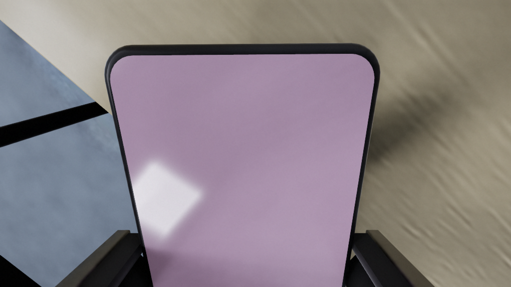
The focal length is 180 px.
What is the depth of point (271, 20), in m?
0.094
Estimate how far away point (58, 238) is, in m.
1.235
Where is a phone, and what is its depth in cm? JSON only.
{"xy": [228, 154], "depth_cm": 5.2}
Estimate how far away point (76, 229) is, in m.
1.193
